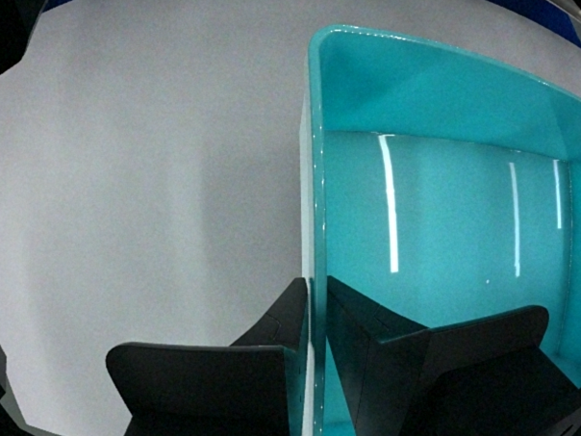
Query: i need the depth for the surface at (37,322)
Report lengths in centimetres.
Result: 19.3 centimetres
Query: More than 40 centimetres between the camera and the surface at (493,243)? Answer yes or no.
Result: No
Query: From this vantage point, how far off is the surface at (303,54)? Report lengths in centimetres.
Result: 21.7 centimetres
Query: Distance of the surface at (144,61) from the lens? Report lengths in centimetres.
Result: 20.5 centimetres
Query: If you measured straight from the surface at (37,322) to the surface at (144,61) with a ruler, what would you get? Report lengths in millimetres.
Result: 262 millimetres
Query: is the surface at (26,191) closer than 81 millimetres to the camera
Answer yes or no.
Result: No
